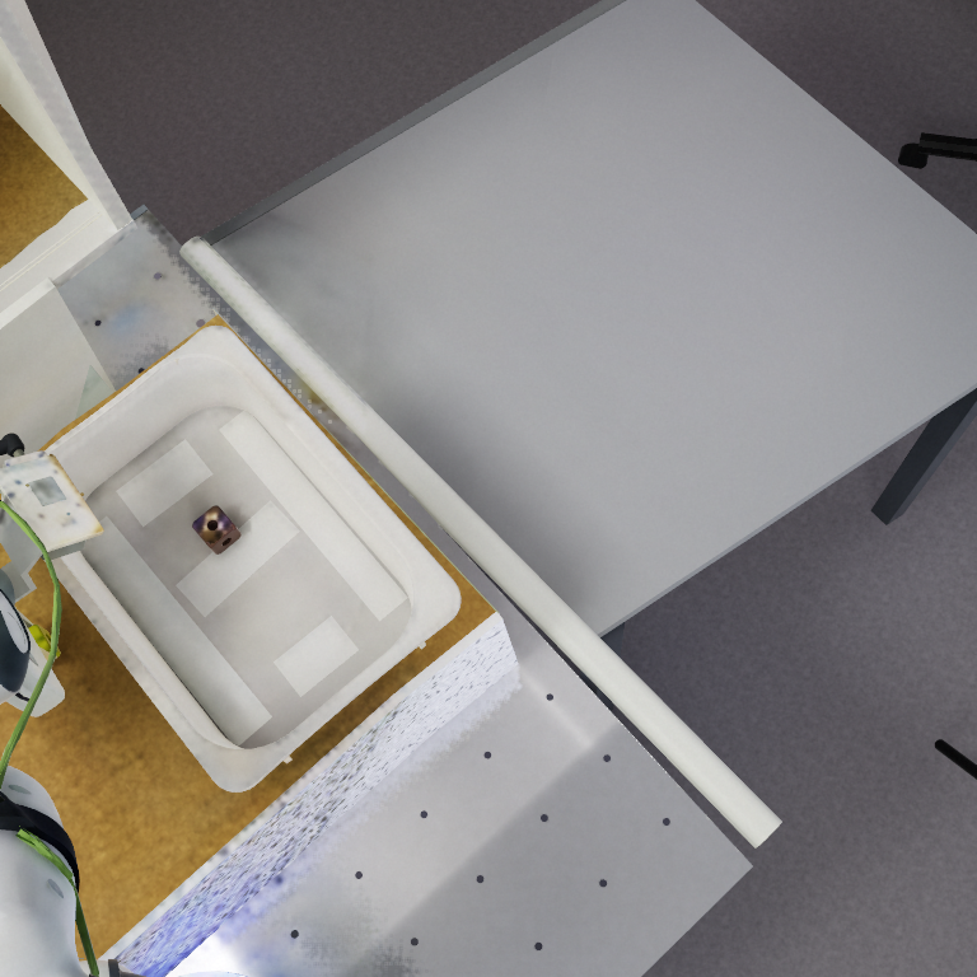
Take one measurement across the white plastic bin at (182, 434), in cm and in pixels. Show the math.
Physical size ≈ 29.4 cm
Edge pixels: (114, 651), (343, 456)
Size in pixels = √((343 - 114)² + (651 - 456)²) = 301 px
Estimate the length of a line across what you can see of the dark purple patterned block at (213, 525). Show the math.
Physical size ≈ 4.5 cm
Edge pixels: (203, 514), (230, 546)
Size in pixels = √((230 - 203)² + (546 - 514)²) = 42 px
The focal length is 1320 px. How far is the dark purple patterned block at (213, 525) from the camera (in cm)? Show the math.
Distance = focal length × physical size / size in pixels = 1320 × 4.5 / 42 = 141.4 cm
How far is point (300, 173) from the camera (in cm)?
273.6
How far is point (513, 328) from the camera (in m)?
1.697
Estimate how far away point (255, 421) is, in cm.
146.3
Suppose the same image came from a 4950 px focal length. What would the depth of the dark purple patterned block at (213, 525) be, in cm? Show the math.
Distance = focal length × physical size / size in pixels = 4950 × 4.5 / 42 = 530.4 cm
